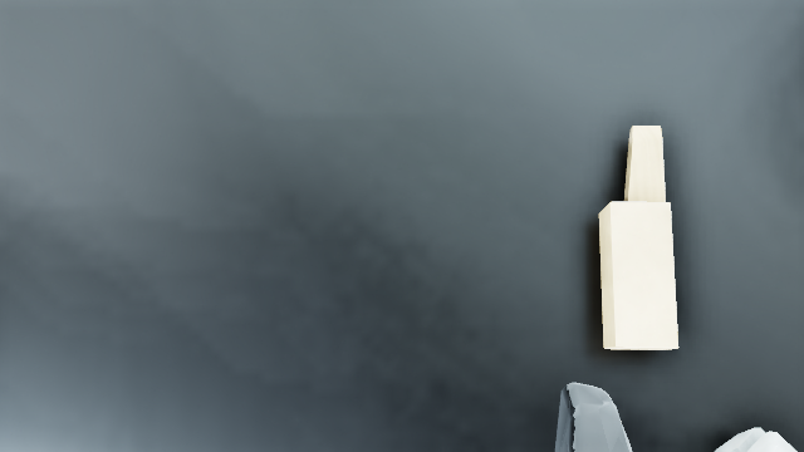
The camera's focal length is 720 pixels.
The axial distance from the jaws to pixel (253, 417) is 4.4 cm.
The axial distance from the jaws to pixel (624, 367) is 5.1 cm.
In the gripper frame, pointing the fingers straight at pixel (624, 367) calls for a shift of 0.1 cm to the left and 1.6 cm down.
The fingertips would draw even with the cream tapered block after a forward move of 4.8 cm.
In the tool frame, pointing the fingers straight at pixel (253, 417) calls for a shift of 8.9 cm to the left and 2.8 cm down.
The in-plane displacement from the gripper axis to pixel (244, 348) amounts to 9.2 cm to the left and 1.4 cm down.
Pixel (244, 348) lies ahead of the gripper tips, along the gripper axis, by 5.2 cm.
